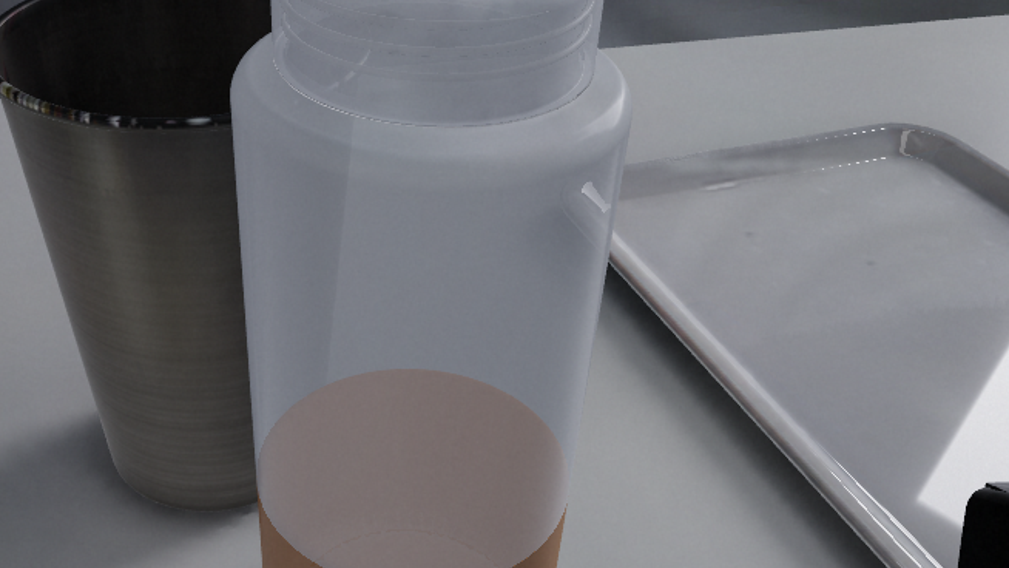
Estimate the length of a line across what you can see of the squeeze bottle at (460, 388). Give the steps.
True span ≈ 6.4 cm
Edges: (250, 378), (586, 394)
Apparent span = √((586 − 250)² + (394 − 378)²) = 336 px
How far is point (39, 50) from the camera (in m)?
0.271
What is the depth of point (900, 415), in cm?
34.4
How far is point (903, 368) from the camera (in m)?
0.363
